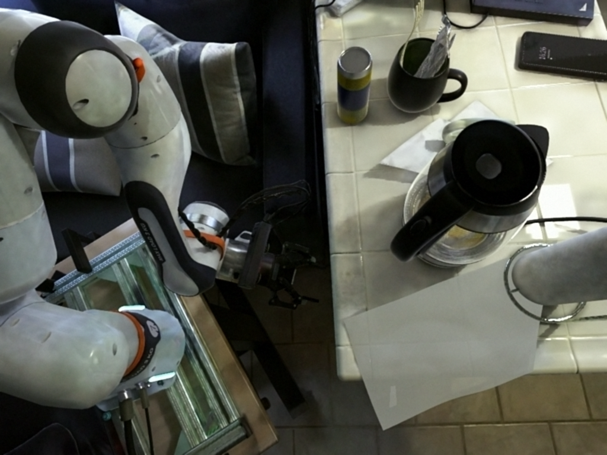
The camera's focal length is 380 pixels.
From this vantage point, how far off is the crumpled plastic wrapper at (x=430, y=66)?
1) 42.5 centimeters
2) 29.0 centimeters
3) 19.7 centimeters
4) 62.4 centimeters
4
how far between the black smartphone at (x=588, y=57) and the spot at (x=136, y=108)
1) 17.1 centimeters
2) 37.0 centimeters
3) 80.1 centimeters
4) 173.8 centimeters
3
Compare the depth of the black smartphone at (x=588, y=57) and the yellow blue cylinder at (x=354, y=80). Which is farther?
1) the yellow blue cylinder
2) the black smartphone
2
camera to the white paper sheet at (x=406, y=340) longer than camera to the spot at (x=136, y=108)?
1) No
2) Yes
2
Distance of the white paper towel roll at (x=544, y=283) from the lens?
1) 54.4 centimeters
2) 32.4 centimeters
1
